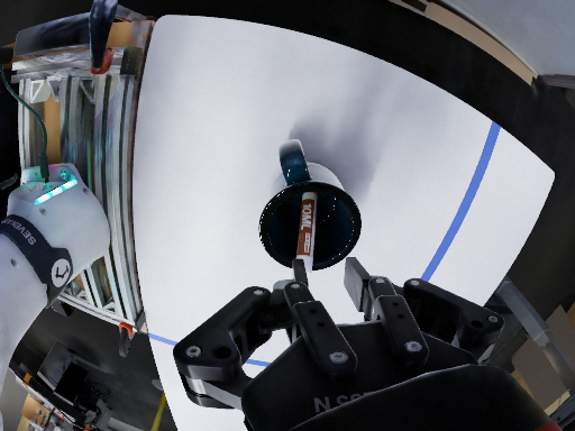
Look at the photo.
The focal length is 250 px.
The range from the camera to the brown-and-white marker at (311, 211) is 27.4 cm.
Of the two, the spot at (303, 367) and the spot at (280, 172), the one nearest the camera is the spot at (303, 367).
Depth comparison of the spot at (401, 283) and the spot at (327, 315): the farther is the spot at (401, 283).
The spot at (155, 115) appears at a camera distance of 28.1 cm.
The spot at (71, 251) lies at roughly 23.2 cm from the camera.
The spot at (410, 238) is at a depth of 36.5 cm.
